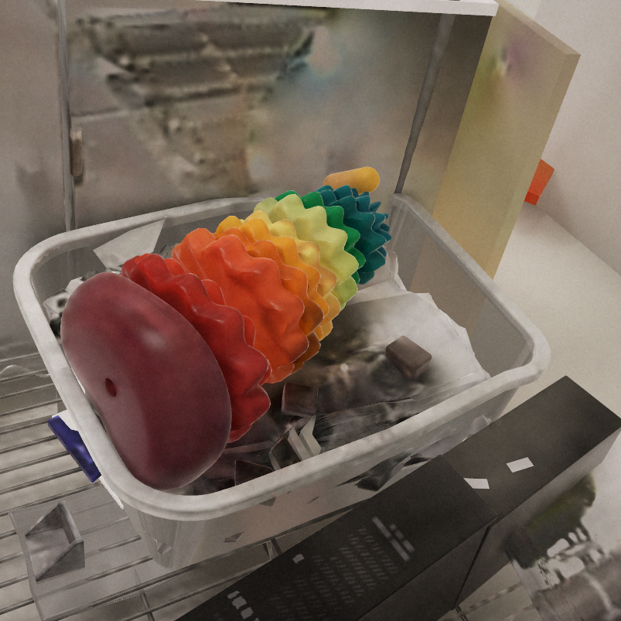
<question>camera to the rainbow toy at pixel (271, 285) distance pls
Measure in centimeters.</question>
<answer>50.0 cm</answer>
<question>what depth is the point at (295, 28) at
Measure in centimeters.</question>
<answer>64.0 cm</answer>
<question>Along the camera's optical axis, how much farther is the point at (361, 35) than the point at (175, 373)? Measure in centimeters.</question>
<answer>22.4 cm</answer>
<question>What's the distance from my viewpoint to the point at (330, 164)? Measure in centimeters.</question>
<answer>75.2 cm</answer>
